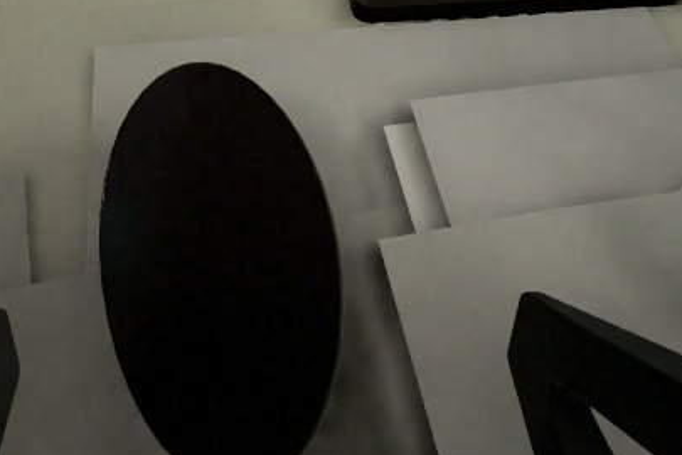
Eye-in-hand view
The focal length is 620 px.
Input: Is the closest approach of the TCP's axis to the white paper at 583,157 within 4 centimeters? True or false?
Output: False.
Input: Is the closest approach of the TCP's axis to the spot at pixel 386,449 within 5 centimeters? True or false?
Output: False.
Input: whats the distance gripper tips -> the black mouse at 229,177
Report lengths in centimetres. Number only.
Output: 6.0
Input: What advance is still needed to bring the fingertips level with the white paper at 583,157? Report lengths in centimetres. Number only.
Output: 9.3
Input: find the forward offset of the spot at pixel 386,449 from the fingertips along the approach axis
Report lengths in centimetres. Number only.
Output: 2.9
